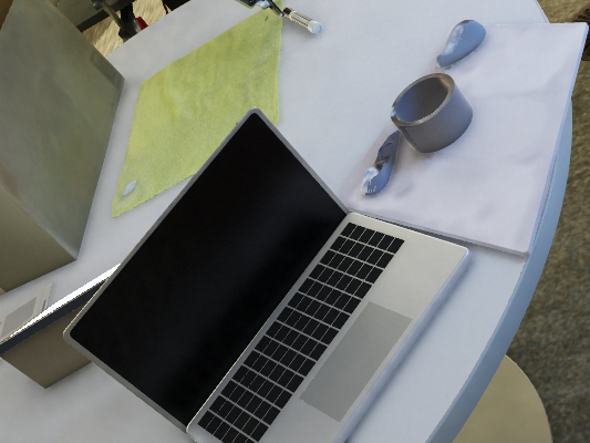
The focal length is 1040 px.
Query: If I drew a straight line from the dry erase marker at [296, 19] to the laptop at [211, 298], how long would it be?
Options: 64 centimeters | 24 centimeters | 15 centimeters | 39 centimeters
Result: 64 centimeters
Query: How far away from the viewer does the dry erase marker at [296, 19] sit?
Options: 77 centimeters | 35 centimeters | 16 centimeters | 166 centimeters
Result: 166 centimeters
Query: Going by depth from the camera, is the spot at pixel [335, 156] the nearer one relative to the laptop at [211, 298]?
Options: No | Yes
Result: No
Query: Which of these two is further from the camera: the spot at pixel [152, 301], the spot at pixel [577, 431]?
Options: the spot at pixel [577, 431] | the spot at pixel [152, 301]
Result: the spot at pixel [577, 431]
